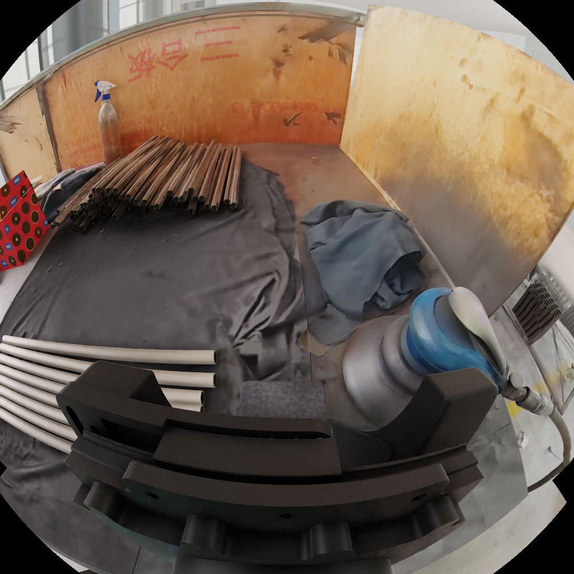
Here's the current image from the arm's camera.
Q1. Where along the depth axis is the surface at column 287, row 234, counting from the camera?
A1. approx. 34.1 centimetres

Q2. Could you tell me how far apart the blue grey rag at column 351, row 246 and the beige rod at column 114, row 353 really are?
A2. approx. 28.0 centimetres

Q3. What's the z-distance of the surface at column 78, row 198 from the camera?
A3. approx. 37.8 centimetres

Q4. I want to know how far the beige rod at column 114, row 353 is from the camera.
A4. approx. 18.9 centimetres

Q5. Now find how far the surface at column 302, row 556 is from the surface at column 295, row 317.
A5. approx. 22.5 centimetres

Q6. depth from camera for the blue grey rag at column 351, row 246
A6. approx. 27.3 centimetres

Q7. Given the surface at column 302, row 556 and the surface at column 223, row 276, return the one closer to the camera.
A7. the surface at column 302, row 556

